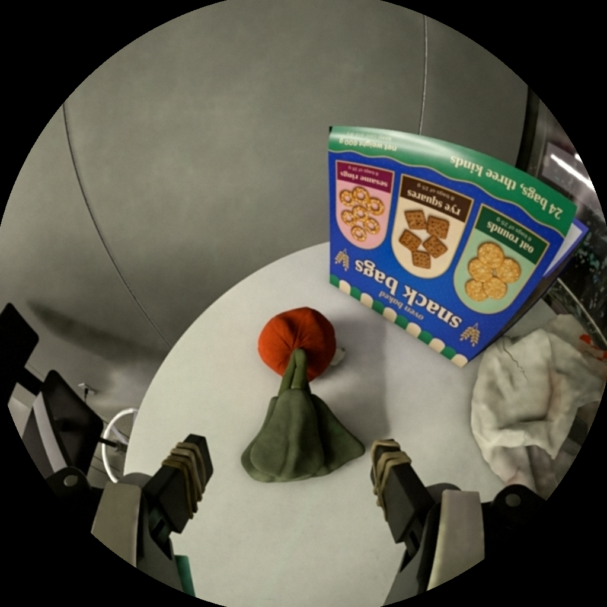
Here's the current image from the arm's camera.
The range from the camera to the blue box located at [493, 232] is 4.7 inches.
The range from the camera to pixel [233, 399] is 8.2 inches.
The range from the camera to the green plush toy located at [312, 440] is 5.7 inches.
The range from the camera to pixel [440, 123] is 17.9 inches.
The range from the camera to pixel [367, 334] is 10.5 inches.
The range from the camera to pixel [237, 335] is 10.5 inches.
